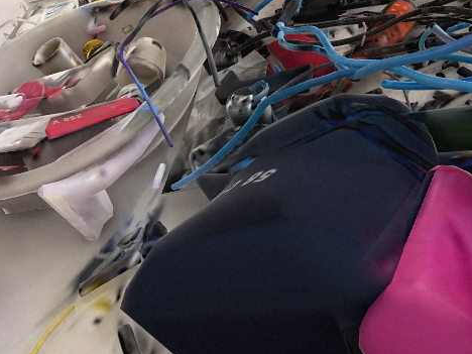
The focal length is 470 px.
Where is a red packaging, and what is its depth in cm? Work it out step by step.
Pixel: (52, 129)
Endpoints: (44, 130), (136, 99)
Size in the image = √((136 - 44)² + (130 - 99)²) = 97 px
Physical size ≈ 7.3 cm
Depth = focal length × physical size / size in the image = 470 × 7.3 / 97 = 35.4 cm
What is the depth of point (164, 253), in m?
0.173
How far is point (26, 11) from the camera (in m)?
0.659
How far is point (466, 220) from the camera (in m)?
0.149
